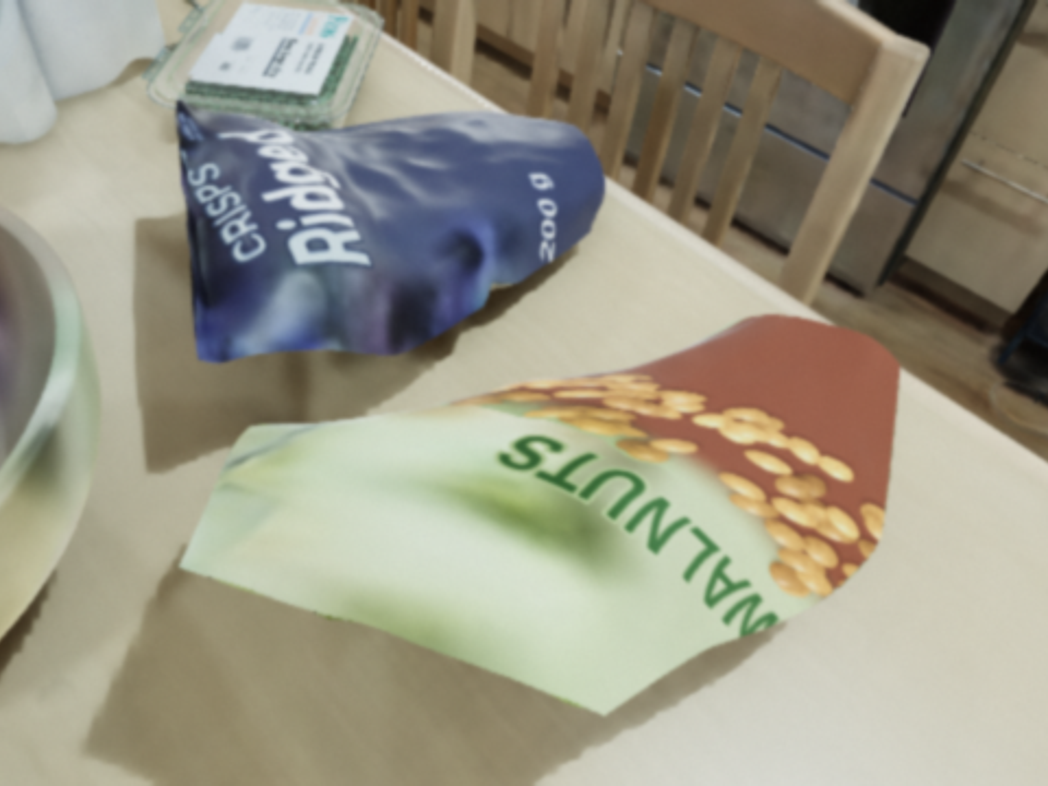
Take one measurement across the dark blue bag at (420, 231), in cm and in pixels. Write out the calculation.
Physical size: about 24.6 cm
Endpoints: (188, 231), (589, 231)
Size in the image = 589 - 188 = 401 px
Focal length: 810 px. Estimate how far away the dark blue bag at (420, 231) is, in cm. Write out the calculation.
Depth = focal length * physical size / size in the image = 810 * 24.6 / 401 = 49.7 cm
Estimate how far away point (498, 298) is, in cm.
53.1
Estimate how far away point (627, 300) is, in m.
0.54
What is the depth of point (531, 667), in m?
0.24
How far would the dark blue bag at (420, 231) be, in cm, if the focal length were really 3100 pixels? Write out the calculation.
Depth = focal length * physical size / size in the image = 3100 * 24.6 / 401 = 190.2 cm
